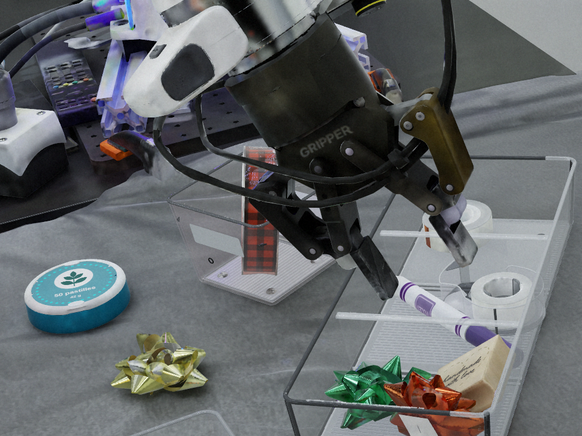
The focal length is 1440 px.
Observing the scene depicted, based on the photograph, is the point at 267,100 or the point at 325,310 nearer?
the point at 267,100

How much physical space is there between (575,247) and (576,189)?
0.313 feet

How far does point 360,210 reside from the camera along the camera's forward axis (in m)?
1.18

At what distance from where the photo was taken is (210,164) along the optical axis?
1.26 metres

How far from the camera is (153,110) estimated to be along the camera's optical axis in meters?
0.80

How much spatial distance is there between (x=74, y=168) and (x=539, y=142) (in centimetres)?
42.6

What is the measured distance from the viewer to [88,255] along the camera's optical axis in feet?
3.86

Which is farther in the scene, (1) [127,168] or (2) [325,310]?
(1) [127,168]

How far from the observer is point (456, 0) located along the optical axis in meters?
1.59

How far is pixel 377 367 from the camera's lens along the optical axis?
933mm

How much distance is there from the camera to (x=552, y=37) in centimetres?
245.1

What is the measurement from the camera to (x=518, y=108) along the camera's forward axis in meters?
1.29

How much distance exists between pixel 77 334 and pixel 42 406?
0.296ft

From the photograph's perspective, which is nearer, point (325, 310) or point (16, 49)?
point (325, 310)

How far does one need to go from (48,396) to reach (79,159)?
39.6 centimetres

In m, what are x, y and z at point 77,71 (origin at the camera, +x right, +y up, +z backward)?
(-0.219, 0.150, -1.472)

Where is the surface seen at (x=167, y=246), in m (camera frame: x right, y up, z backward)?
(-0.101, -0.023, -1.173)

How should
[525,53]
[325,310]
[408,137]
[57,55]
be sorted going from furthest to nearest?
[57,55] > [525,53] > [408,137] > [325,310]

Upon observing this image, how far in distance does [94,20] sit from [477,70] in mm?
382

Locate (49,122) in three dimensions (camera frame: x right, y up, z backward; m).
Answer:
(-0.220, 0.087, -1.311)

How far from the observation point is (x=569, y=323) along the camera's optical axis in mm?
989

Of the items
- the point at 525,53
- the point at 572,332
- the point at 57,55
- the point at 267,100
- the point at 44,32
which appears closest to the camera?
the point at 267,100

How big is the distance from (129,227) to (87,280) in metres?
0.12
